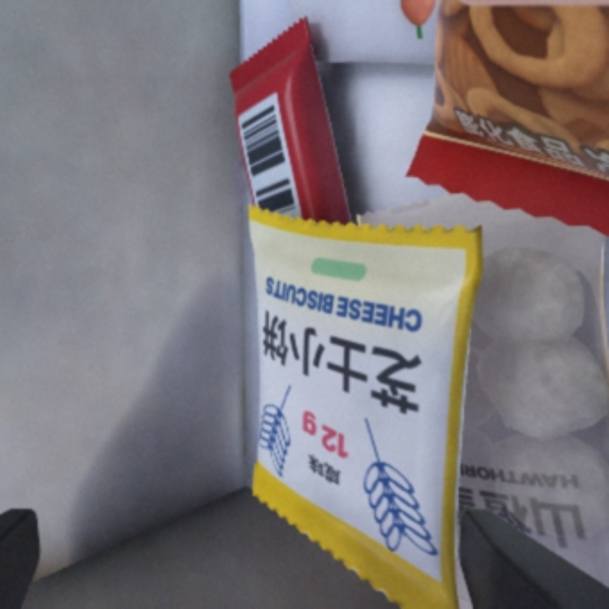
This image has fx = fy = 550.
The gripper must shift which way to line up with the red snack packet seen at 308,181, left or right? Right.
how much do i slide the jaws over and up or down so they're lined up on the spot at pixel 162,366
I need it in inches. 1.2 in left, then 0.2 in up.
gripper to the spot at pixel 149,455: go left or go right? Left.
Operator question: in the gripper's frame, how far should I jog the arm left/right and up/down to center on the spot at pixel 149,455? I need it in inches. 1.4 in left, then 0.9 in down.
